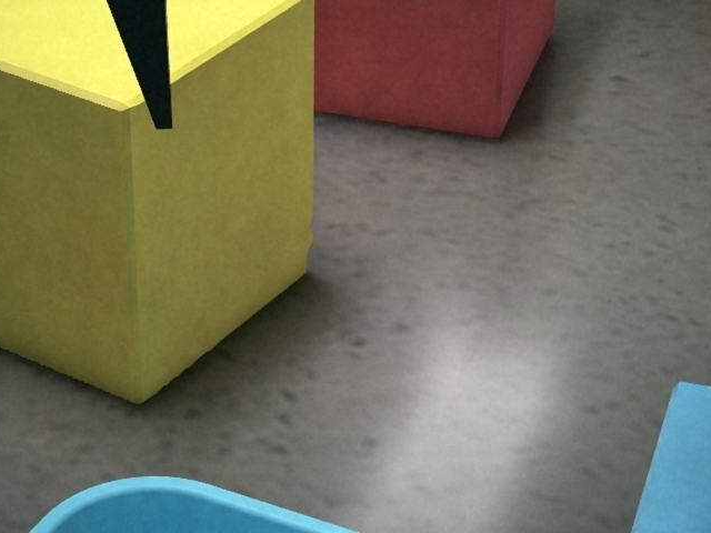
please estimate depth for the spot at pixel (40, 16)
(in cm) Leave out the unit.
39.5
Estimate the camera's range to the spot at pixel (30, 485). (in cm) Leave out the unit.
38.3
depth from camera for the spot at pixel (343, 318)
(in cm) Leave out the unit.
42.6
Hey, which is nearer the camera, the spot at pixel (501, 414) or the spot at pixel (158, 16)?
spot at pixel (158, 16)
